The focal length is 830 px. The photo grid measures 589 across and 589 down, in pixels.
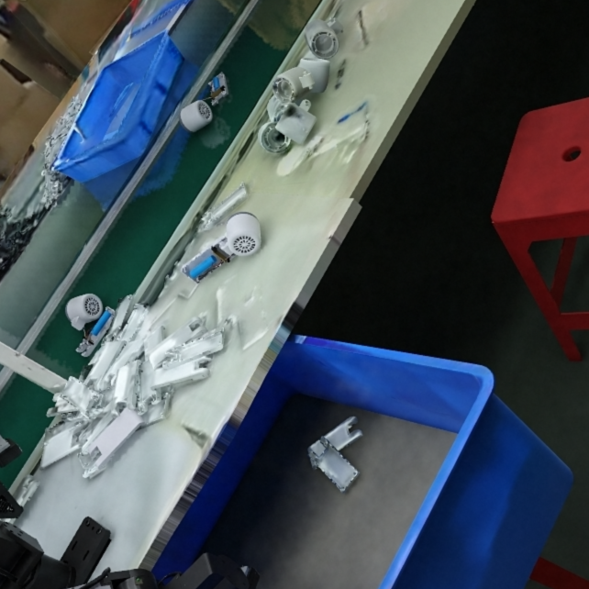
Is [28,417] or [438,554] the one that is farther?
[28,417]

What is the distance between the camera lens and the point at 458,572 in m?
0.973

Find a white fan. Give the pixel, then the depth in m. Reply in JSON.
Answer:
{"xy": [89, 311], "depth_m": 1.614}

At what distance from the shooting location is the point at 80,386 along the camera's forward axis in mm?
1406

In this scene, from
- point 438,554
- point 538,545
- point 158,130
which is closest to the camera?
point 438,554

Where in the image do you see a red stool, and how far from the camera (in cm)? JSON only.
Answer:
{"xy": [583, 207], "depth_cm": 135.1}

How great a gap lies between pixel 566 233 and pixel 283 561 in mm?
727

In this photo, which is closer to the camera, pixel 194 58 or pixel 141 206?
pixel 141 206

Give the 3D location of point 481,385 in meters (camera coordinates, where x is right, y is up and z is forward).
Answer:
(0.216, -0.106, 0.954)

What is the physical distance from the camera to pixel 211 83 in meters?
1.887

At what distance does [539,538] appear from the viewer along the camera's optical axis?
106.7 centimetres

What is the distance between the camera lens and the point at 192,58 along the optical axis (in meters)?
2.081

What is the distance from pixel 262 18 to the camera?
1.923 m

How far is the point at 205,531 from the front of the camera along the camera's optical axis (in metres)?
1.462

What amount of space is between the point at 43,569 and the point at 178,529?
33.1 cm

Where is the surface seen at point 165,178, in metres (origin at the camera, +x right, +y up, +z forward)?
(-0.279, 0.251, 1.792)

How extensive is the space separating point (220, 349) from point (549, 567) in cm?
60.8

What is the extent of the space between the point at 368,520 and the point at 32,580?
48.9 cm

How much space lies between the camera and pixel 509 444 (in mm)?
998
